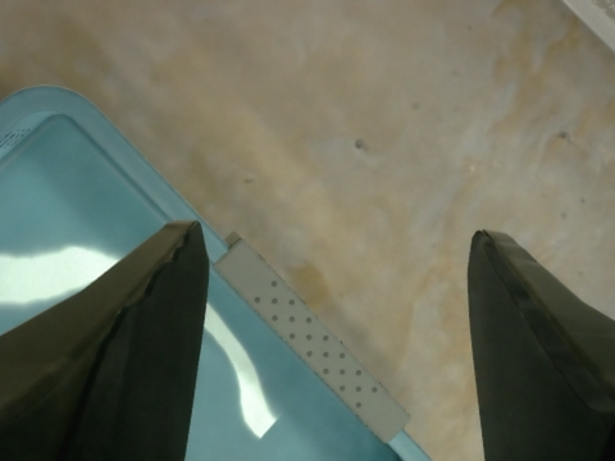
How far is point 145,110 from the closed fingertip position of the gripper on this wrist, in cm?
18.9

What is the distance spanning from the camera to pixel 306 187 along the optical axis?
1.098 feet

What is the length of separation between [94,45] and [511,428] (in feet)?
0.78

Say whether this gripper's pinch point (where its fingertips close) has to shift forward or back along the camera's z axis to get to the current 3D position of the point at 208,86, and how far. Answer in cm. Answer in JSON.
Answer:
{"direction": "forward", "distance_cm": 17.7}

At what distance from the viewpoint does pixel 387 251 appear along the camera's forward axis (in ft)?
1.14

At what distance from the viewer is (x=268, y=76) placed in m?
0.32

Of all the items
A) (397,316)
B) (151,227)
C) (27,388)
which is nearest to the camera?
(27,388)

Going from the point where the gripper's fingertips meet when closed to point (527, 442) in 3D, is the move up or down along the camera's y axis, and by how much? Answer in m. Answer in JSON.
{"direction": "down", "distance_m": 0.026}

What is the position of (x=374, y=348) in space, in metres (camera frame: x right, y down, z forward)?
(0.027, 0.047, 0.353)

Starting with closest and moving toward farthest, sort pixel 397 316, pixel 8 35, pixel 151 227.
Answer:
pixel 8 35 < pixel 151 227 < pixel 397 316

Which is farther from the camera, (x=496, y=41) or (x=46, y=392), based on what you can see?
(x=496, y=41)

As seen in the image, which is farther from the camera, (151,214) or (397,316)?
(397,316)

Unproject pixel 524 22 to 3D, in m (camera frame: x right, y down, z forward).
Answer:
(0.084, -0.081, 0.341)

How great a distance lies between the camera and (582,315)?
0.10 m

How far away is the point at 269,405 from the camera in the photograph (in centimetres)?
34.5

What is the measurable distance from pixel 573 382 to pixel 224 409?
0.876 ft

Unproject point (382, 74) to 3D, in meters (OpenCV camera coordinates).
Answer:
(0.028, -0.058, 0.333)

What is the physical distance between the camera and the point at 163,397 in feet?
0.40

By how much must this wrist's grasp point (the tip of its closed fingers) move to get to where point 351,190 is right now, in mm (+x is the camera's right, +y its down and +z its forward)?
(13, -14, 195)

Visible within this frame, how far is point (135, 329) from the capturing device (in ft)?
0.35

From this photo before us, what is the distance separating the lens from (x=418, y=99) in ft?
1.11

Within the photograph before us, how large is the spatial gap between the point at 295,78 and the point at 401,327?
0.11 m

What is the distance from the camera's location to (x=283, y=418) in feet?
1.14

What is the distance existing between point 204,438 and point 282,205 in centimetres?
9.4

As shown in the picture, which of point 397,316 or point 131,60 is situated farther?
point 397,316

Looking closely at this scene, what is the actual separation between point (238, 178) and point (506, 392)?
221 mm

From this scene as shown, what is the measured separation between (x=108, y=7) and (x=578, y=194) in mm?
196
